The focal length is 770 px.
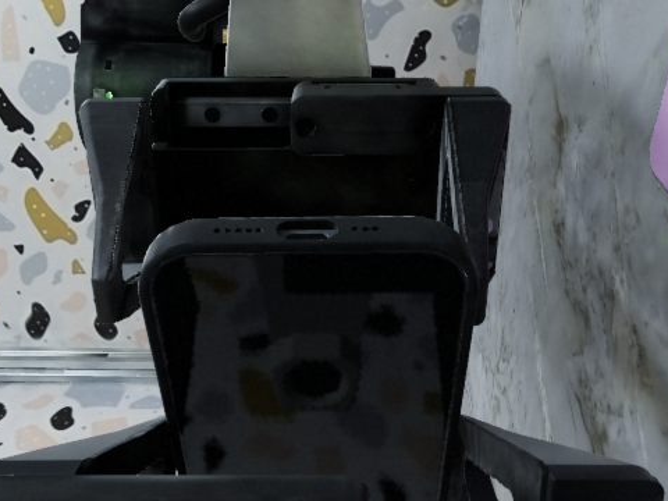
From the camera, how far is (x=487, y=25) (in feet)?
2.193

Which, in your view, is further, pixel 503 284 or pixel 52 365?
pixel 52 365

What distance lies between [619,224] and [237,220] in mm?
256

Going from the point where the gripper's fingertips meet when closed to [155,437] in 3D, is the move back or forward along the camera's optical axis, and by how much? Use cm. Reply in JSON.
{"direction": "back", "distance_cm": 2.8}

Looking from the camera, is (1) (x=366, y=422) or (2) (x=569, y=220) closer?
(1) (x=366, y=422)

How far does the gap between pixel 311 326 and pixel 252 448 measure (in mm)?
48

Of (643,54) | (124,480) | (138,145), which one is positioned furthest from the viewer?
(643,54)

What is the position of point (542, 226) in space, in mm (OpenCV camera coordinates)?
(133, -16, 496)

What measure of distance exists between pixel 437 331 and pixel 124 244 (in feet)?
0.293

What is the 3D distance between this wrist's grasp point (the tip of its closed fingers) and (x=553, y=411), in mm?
290

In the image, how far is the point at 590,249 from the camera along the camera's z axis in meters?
0.407

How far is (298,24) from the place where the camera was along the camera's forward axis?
0.256 meters

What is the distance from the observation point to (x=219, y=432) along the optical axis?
0.656 feet

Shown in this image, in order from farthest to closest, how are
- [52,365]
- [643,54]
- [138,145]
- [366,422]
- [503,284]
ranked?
[52,365] > [503,284] > [643,54] > [138,145] > [366,422]

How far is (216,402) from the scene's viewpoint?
0.193 m

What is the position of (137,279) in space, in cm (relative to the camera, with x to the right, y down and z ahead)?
(-5.8, 0.8, 22.7)

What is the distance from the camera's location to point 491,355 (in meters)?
0.632

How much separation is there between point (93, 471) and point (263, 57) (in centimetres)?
16.7

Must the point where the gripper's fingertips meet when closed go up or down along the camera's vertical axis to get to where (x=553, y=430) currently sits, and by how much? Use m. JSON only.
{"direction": "down", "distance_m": 0.055}

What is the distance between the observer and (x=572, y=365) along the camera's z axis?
433 millimetres

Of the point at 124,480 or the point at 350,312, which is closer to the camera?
the point at 124,480

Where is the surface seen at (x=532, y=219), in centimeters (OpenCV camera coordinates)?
(13.3, -2.1, 51.9)

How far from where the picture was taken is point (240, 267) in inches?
6.52

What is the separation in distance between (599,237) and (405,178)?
16.6cm

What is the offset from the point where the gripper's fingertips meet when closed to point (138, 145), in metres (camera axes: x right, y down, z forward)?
(-0.054, -0.085, 0.019)

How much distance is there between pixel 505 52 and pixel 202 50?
33.1 cm

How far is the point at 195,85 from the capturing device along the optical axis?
10.68 inches
